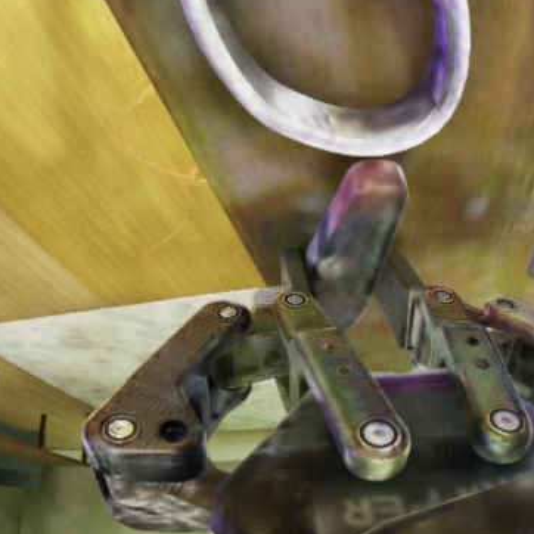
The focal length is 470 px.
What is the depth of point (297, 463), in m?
0.079
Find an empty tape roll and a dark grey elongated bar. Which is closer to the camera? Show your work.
Empty tape roll: at (322, 124), depth ≈ 10.9 cm
Dark grey elongated bar: at (353, 255), depth ≈ 14.9 cm
Compare the depths: 10.9 < 14.9
Answer: empty tape roll
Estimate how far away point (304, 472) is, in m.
0.078
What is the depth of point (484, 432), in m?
0.077
